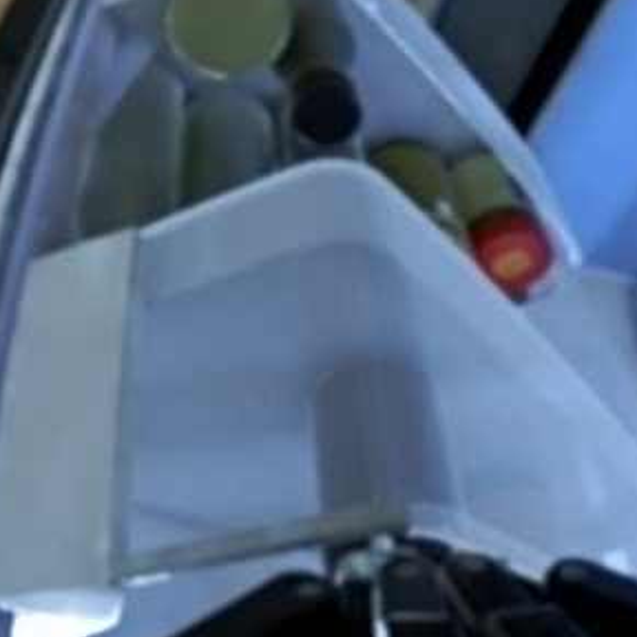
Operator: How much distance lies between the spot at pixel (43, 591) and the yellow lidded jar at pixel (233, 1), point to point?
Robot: 24.1 centimetres.
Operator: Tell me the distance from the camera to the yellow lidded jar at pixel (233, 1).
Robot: 27.2 centimetres.
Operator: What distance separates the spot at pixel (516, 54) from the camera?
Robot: 53.0 centimetres.
